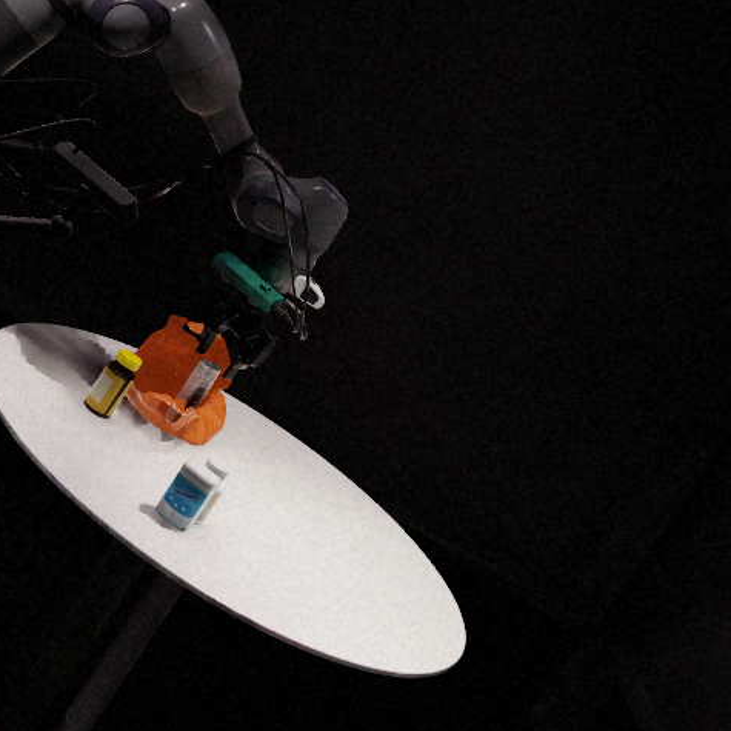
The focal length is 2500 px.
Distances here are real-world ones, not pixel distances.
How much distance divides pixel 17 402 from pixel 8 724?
59.46 inches

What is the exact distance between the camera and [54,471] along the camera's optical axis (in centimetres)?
360.8

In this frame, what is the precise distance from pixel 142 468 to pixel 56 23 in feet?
2.25

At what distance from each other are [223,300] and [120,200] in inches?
27.56

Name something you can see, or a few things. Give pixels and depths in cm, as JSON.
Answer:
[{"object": "yellow lidded bottle", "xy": [106, 390], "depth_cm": 389.5}]

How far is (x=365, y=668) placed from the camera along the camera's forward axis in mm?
3671

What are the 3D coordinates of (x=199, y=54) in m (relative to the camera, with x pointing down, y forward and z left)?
(-0.474, 3.805, 0.253)

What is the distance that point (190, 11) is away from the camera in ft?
12.44

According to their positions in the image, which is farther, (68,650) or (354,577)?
(68,650)

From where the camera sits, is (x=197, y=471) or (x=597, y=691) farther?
(x=597, y=691)

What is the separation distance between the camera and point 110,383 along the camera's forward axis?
12.770 feet

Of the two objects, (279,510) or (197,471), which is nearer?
(197,471)

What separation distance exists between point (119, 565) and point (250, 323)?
1.09 m

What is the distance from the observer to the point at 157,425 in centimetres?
402.3

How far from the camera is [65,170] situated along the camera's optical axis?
3.46 metres

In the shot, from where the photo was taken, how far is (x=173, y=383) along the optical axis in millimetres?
4234

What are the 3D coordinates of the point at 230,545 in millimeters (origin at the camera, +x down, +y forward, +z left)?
(271, 3766, 204)

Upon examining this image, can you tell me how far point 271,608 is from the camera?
3.64 m
